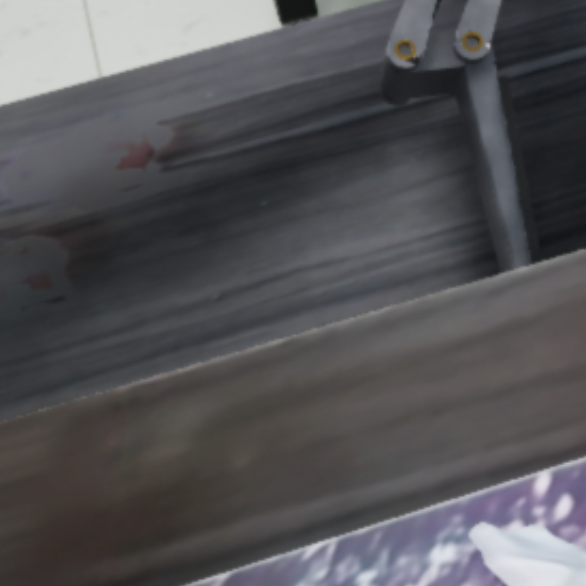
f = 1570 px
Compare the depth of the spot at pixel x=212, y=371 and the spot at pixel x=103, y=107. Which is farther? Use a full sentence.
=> Between the spot at pixel x=103, y=107 and the spot at pixel x=212, y=371, the one that lies farther from the camera is the spot at pixel x=103, y=107.
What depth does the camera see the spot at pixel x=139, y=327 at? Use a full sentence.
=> From where the picture was taken, the spot at pixel x=139, y=327 is about 536 mm away.
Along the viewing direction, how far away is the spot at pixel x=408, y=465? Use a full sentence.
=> The spot at pixel x=408, y=465 lies at roughly 344 mm from the camera.
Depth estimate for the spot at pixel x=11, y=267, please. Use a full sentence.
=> Looking through the camera, the spot at pixel x=11, y=267 is about 566 mm away.
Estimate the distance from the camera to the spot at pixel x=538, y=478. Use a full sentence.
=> In this image, the depth of the spot at pixel x=538, y=478 is roughly 333 mm.
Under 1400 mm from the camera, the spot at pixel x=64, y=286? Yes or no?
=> Yes
